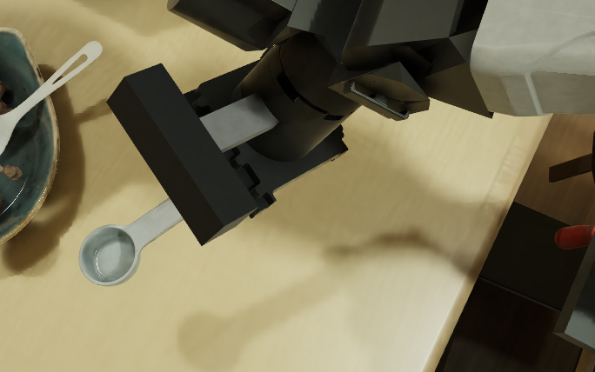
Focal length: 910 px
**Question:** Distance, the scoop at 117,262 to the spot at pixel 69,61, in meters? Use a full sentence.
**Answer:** The distance separating the scoop at 117,262 and the spot at pixel 69,61 is roughly 0.181 meters.

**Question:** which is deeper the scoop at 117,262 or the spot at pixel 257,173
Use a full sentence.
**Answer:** Of the scoop at 117,262 and the spot at pixel 257,173, the more remote from the camera is the scoop at 117,262.

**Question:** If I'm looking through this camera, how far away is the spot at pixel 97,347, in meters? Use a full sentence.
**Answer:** Relative to the camera, the spot at pixel 97,347 sits at a depth of 0.727 meters.

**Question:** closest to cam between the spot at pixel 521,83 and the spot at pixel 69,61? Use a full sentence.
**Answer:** Between the spot at pixel 521,83 and the spot at pixel 69,61, the lens is nearest to the spot at pixel 521,83.

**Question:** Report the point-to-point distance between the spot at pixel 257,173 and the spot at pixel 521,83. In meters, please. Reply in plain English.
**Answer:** Straight-line distance, the spot at pixel 257,173 to the spot at pixel 521,83: 0.185 meters.

